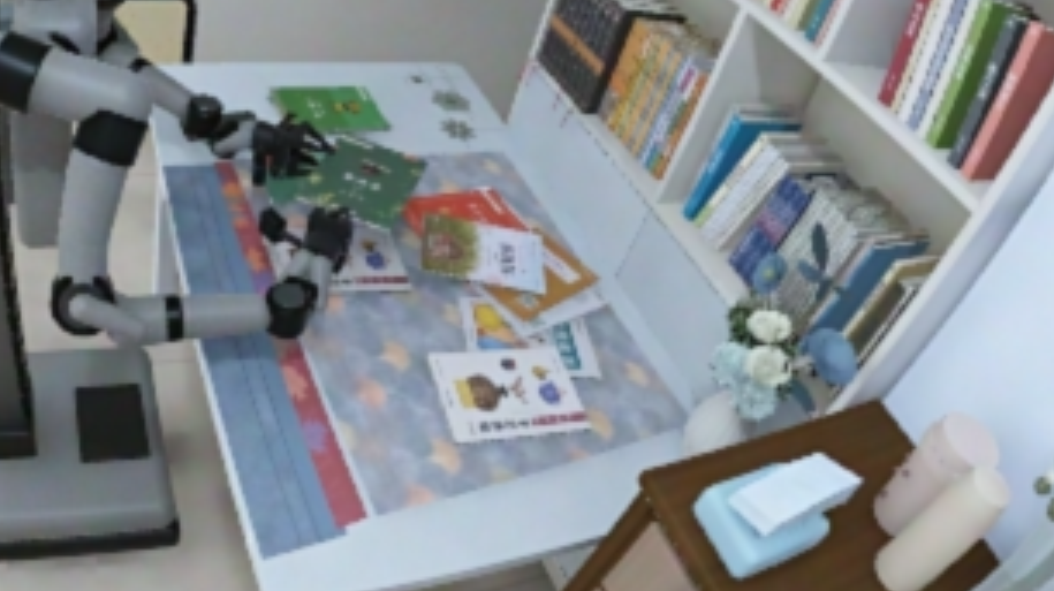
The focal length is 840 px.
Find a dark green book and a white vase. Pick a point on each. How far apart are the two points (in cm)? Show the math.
Dark green book: at (340, 181), depth ≈ 141.6 cm
White vase: at (713, 423), depth ≈ 121.5 cm
Gap across the image ≈ 69.5 cm
Depth gap = 141.6 - 121.5 = 20.1 cm
Distance = √(gap across the image² + depth gap²) = √(69.5² + 20.1²) = 72.3 cm
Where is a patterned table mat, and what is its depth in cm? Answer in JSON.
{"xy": [388, 381], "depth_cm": 126.5}
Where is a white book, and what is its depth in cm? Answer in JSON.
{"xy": [506, 402], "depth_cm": 127.3}
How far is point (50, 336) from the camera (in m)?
2.050
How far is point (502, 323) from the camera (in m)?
1.419
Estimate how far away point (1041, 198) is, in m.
0.907
